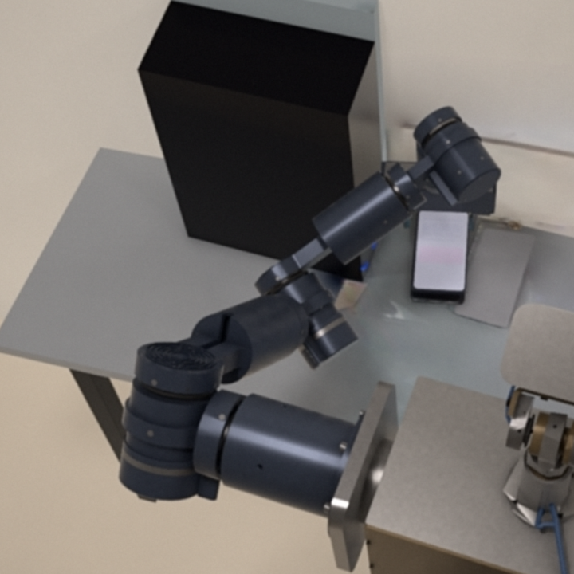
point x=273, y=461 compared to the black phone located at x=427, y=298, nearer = Point x=273, y=461.
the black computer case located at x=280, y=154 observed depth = 1.7 m.
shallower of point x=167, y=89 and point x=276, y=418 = Point x=276, y=418.
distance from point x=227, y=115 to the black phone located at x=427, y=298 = 0.4 m.
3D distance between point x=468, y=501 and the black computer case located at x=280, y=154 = 0.7 m.
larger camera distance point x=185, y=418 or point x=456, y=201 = Point x=456, y=201.
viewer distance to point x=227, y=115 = 1.7 m.
